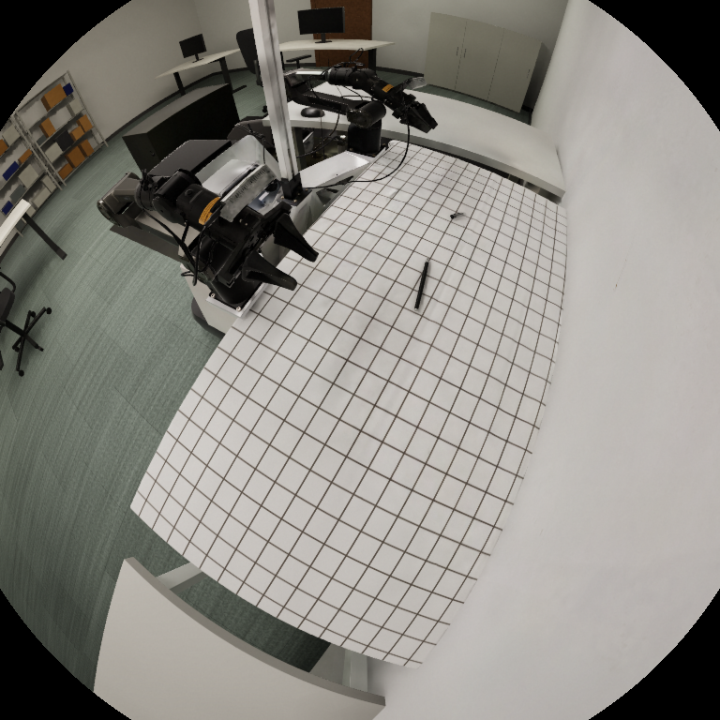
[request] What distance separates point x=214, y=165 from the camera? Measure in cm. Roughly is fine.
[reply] About 65 cm
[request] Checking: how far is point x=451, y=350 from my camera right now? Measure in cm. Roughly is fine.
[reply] About 51 cm
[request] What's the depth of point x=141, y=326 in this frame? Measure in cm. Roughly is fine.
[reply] About 138 cm
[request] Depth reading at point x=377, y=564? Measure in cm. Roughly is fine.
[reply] About 38 cm
